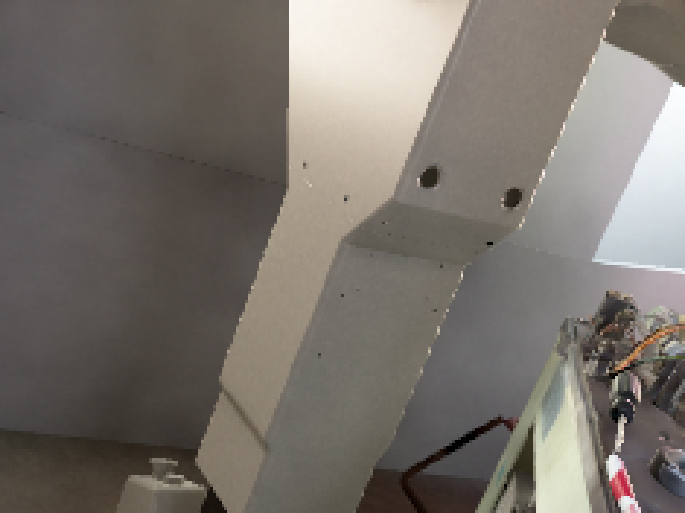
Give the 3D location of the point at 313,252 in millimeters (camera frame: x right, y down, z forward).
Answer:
(-33, -5, 1263)

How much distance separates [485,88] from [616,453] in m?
0.454

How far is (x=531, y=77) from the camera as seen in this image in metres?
1.158

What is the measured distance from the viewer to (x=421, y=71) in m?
1.141

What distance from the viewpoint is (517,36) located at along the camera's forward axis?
3.694 feet

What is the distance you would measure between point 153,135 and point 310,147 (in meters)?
1.478

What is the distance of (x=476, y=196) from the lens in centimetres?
119.4

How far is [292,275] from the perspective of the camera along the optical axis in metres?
1.293

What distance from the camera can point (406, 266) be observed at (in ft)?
4.169

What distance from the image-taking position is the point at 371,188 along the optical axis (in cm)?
118.5

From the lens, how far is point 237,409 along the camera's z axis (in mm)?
1368

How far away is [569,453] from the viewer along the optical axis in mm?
938

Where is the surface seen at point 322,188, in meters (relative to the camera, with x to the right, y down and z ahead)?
(-0.023, -0.078, 1.267)

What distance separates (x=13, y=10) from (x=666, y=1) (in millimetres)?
1639

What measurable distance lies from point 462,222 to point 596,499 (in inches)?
18.52

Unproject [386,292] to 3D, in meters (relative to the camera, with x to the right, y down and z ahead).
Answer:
(0.051, 0.042, 1.273)

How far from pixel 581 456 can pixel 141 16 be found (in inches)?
77.10
